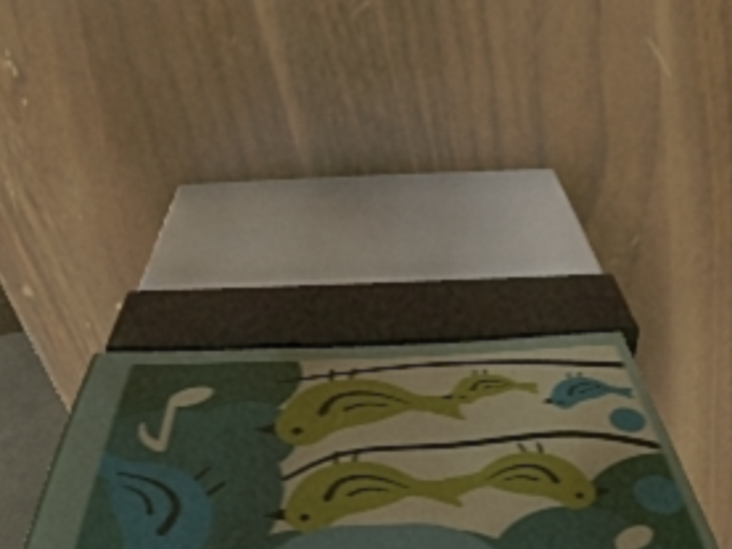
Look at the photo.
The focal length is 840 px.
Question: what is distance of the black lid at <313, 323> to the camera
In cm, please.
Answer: 17.5 centimetres.

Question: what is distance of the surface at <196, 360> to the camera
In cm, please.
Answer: 16.5 centimetres.

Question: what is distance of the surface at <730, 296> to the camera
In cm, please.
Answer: 26.5 centimetres.

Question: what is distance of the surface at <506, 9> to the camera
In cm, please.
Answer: 21.4 centimetres.

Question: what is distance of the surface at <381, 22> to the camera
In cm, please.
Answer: 21.6 centimetres.

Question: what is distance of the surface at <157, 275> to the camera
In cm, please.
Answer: 19.6 centimetres.

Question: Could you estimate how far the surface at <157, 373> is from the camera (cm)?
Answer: 16.1 centimetres.

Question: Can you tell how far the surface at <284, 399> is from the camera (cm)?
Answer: 15.3 centimetres.

